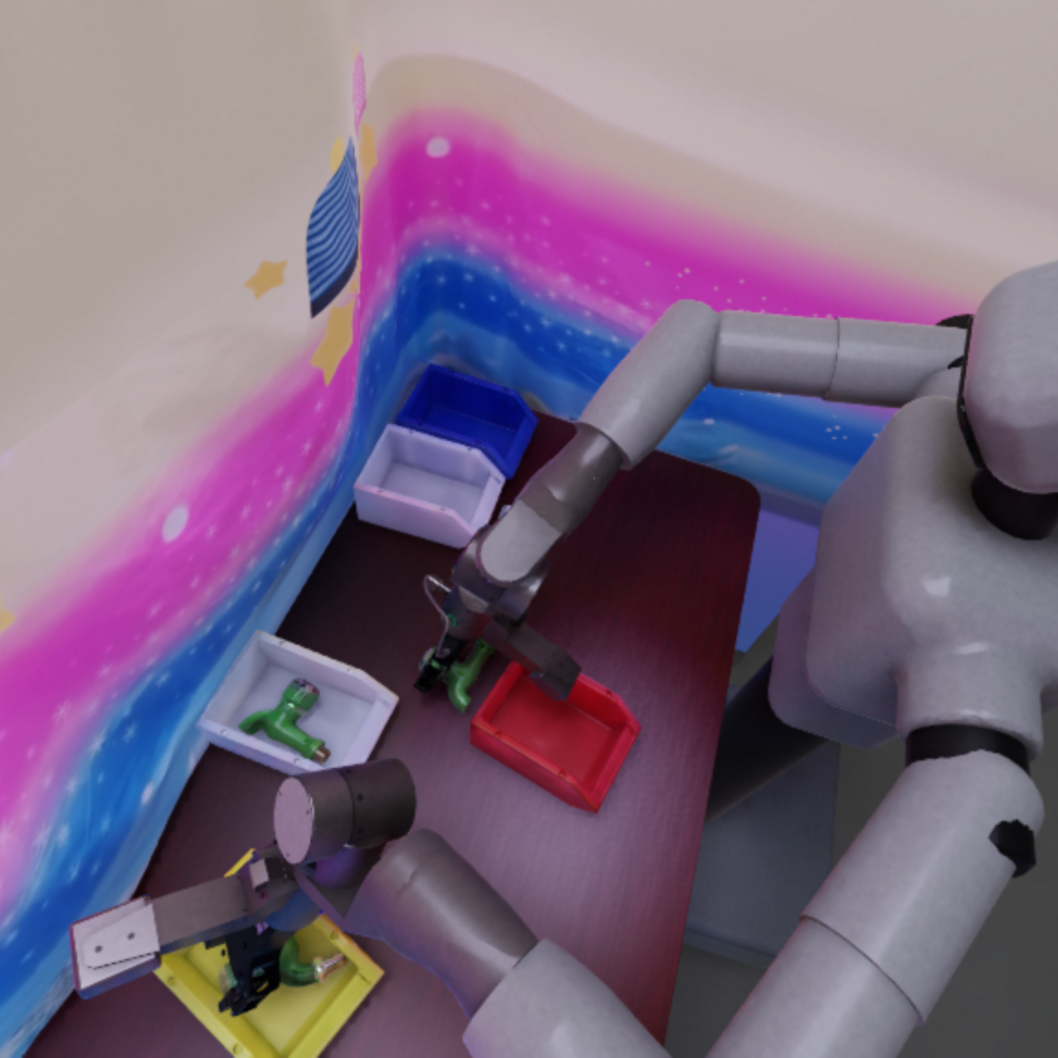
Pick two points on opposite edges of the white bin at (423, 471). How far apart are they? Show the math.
Real span: about 18.5 cm
Edge pixels: (364, 468), (493, 506)
Apparent span = sqrt((493 - 364)^2 + (506 - 468)^2) = 134 px
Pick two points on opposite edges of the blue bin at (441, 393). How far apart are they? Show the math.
Real span: about 18.8 cm
Edge pixels: (415, 388), (528, 443)
Apparent span = sqrt((528 - 415)^2 + (443 - 388)^2) = 126 px
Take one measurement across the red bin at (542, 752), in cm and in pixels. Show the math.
Real span: about 18.3 cm
Edge pixels: (492, 689), (620, 766)
Apparent span = sqrt((620 - 492)^2 + (766 - 689)^2) = 149 px
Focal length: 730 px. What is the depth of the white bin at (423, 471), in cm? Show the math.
Distance = focal length * real span / apparent span = 730 * 18.5 / 134 = 100.8 cm
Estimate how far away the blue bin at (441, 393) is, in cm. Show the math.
Distance = focal length * real span / apparent span = 730 * 18.8 / 126 = 108.9 cm
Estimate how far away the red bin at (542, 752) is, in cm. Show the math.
Distance = focal length * real span / apparent span = 730 * 18.3 / 149 = 89.7 cm
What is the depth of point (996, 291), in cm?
50.4
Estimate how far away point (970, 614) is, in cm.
54.2
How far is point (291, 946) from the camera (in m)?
0.740
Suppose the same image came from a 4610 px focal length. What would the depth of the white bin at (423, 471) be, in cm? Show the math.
Distance = focal length * real span / apparent span = 4610 * 18.5 / 134 = 636.5 cm
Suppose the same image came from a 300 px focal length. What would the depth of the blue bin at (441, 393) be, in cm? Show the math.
Distance = focal length * real span / apparent span = 300 * 18.8 / 126 = 44.8 cm
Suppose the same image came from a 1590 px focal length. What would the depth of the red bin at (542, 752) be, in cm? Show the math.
Distance = focal length * real span / apparent span = 1590 * 18.3 / 149 = 195.3 cm
